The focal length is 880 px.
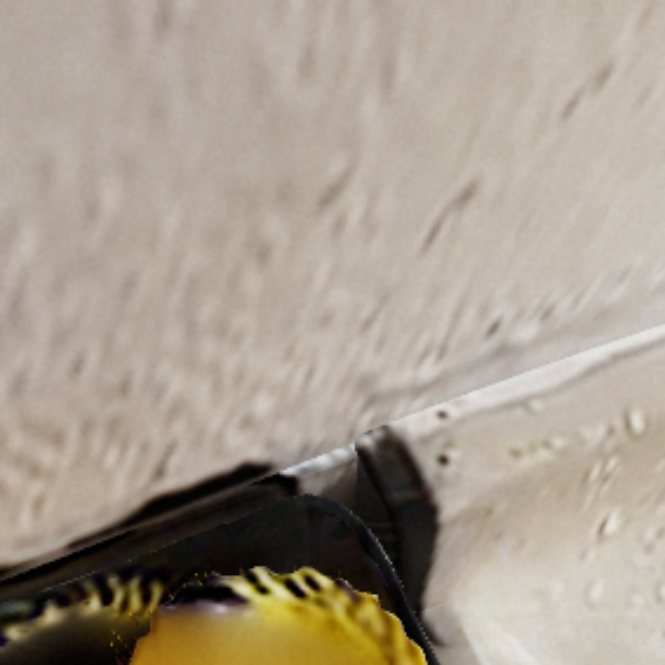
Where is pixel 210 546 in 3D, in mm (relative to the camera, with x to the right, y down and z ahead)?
(-22, 40, 156)

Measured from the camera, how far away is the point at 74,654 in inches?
6.22

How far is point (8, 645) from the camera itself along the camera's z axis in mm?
149

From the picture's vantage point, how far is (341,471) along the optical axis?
0.173m

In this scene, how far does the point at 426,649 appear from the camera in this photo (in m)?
0.150

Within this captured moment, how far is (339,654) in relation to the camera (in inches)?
5.12

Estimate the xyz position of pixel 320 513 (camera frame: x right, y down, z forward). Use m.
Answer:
(-0.002, 0.035, 0.162)

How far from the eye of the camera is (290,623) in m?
0.133

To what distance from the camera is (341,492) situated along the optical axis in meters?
0.180

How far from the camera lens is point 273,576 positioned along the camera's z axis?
142mm

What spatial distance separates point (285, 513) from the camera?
0.160m
